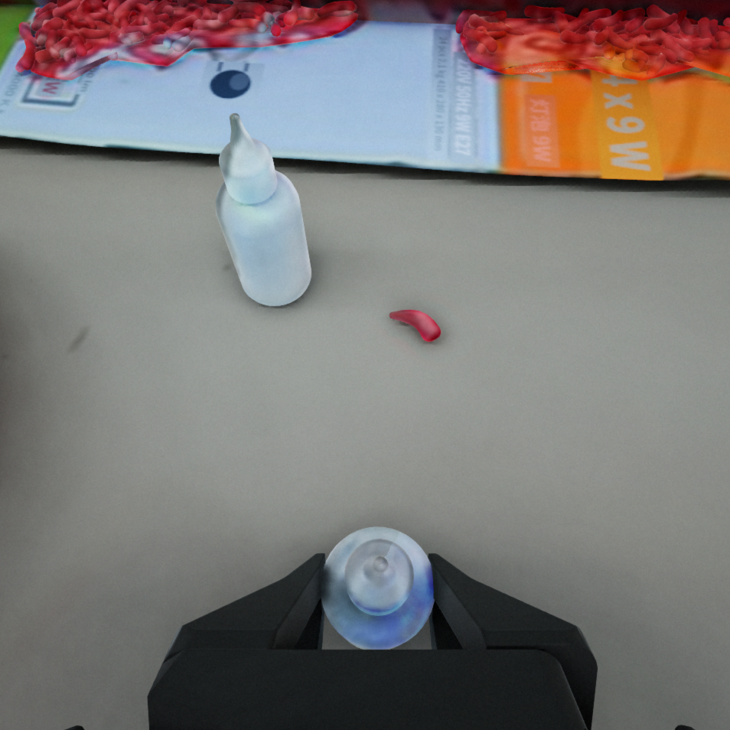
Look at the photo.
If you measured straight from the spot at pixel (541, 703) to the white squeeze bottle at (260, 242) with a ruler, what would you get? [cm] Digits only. 18.0
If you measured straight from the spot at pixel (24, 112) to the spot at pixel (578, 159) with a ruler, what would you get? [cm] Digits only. 28.0
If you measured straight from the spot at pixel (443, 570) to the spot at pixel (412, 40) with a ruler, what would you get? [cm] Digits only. 29.0
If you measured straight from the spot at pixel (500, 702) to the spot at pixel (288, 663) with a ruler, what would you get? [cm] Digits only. 3.6
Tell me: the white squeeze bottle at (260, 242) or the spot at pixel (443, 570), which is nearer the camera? spot at pixel (443, 570)
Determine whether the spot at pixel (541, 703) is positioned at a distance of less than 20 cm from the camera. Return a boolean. True
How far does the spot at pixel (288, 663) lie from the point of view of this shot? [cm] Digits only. 10.5
